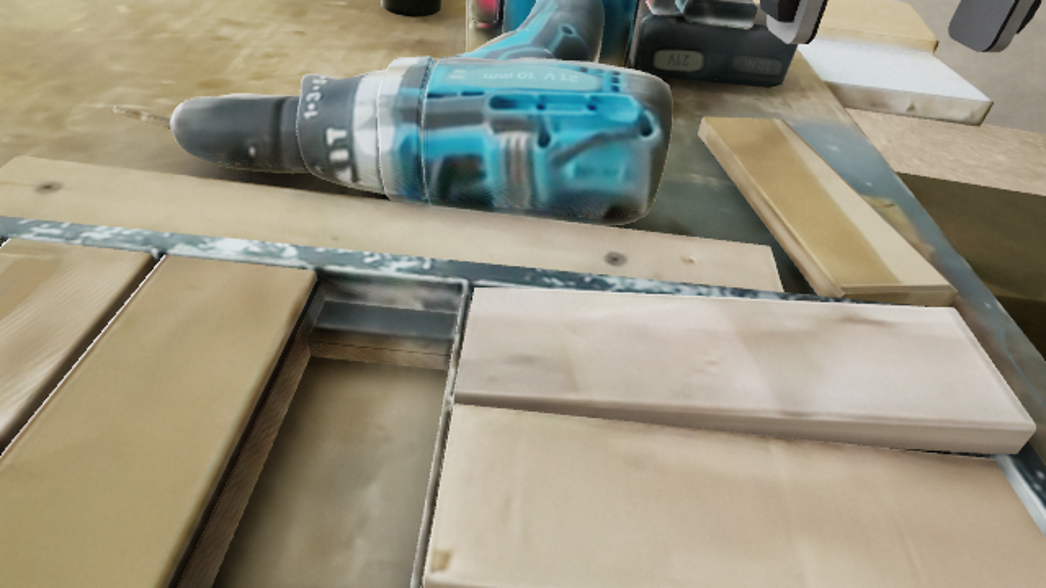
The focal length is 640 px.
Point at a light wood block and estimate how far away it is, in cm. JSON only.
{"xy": [683, 338], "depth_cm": 18.3}
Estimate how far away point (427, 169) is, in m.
0.236
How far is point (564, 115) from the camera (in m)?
0.222
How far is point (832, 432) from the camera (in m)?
0.165
